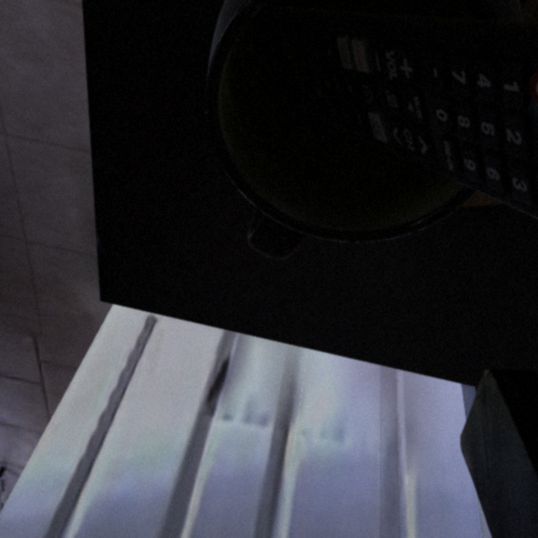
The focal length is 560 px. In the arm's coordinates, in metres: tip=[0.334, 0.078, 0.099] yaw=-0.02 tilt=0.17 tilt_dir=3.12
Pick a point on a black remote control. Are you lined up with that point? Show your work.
Black remote control: pixel (512, 91)
Spot straight below the gripper: (304, 67)
Gap right in the image: about 0.051 m
Gap up in the image: about 0.032 m, after correcting for the viewing angle (in raw pixels, the point is below the landing spot)
Image right, in the arm's axes = (cos(yaw), sin(yaw)) = (cos(-0.02), sin(-0.02)) = (1.000, -0.020)
Image up, in the arm's axes = (-sin(yaw), cos(yaw)) = (0.020, 1.000)
Move = gap right * image right + gap up * image up = 0.051 * (1.000, -0.020) + 0.032 * (0.020, 1.000) = (0.052, 0.031) m
New position = tip + move = (0.334, 0.078) + (0.052, 0.031) = (0.386, 0.109) m
Distance to move = sqrt(0.052^2 + 0.031^2) = 0.061 m
Lined up (within 0.02 m)? 0.061 >= 0.02, so no
